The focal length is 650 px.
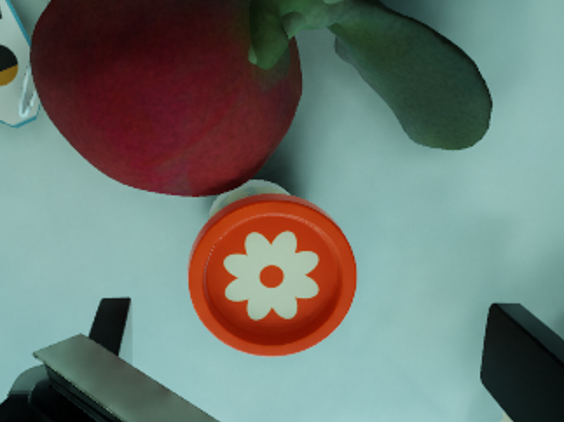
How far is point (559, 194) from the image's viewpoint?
268 mm

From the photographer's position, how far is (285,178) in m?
0.250

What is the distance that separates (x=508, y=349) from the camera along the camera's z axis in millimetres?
154

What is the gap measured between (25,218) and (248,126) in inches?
4.32

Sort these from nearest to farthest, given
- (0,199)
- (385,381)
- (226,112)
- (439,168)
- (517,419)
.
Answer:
(517,419) → (226,112) → (0,199) → (439,168) → (385,381)

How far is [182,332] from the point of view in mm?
263

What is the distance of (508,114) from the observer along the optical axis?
0.839 ft

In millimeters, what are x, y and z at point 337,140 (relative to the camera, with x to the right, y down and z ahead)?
(21, -27, 249)

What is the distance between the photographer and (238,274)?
0.661 feet

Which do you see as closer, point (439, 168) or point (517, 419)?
point (517, 419)

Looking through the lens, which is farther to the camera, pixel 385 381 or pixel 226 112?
pixel 385 381

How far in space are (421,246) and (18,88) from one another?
0.164 metres

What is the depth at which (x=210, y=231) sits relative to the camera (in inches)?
7.56

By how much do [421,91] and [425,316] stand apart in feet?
0.342

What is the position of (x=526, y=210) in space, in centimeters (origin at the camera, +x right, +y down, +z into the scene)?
(9.4, -0.1, 26.8)

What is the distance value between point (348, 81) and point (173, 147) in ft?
0.299

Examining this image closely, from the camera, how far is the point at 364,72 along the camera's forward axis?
9.07 inches

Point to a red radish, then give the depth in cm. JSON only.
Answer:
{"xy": [128, 75], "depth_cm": 16.4}
